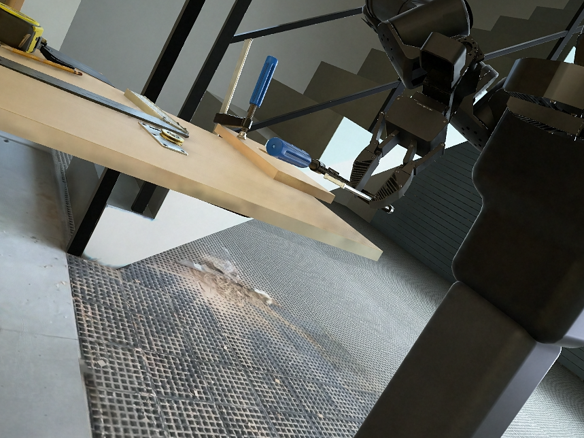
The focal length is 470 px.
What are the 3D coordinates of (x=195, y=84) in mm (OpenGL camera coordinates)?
(-363, 507, -1790)

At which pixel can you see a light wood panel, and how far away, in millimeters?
(281, 169), 796 millimeters

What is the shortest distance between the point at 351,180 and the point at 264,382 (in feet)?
4.60

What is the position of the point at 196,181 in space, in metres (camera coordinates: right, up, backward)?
(-0.096, 0.038, -0.479)

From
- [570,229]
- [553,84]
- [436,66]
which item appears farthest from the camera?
[570,229]

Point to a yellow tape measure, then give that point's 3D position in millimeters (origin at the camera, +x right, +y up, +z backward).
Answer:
(18, 32), at (-340, 232, -601)

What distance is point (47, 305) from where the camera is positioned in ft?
5.00

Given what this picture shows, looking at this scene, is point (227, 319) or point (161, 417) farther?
point (227, 319)

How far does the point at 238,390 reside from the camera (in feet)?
5.56

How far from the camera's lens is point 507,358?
0.72 m

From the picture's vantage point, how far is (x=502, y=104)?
85.0 cm

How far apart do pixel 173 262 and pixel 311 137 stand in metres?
0.93

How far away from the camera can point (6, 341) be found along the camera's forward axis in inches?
51.09

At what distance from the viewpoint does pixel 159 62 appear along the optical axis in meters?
1.69

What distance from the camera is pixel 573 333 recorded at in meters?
0.69

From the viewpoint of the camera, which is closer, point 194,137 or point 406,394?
point 194,137

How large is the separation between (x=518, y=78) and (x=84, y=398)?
1291 millimetres

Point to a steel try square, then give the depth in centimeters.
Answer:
[164,120], 68.4 centimeters

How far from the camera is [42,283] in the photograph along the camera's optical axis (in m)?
1.61

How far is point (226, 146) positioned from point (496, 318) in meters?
0.54
